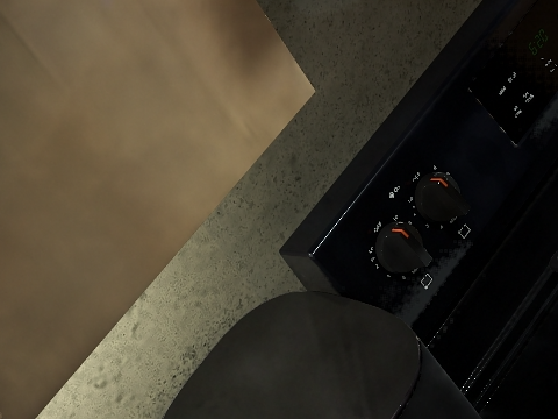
* **the surface at (x=76, y=189) camera distance:** 0.9 m
* **the surface at (x=388, y=165) distance to camera:** 1.4 m
* **measured depth of the surface at (x=458, y=277):** 1.4 m
* **the surface at (x=555, y=386) camera depth:** 1.4 m
* **lens-to-surface at (x=302, y=9) distance:** 1.4 m
* **camera-to-surface at (x=409, y=50) distance:** 1.5 m
